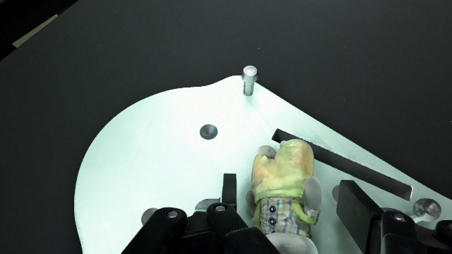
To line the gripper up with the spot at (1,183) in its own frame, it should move 20.1 centimetres left and 1.6 centimetres down.
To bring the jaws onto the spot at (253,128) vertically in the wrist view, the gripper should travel 2.5 centimetres up.
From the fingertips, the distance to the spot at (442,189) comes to 12.8 centimetres.
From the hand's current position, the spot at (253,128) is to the left.
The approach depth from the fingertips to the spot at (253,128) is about 4.8 centimetres.
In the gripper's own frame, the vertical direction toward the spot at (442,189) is down.
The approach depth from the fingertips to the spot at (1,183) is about 3.5 centimetres.
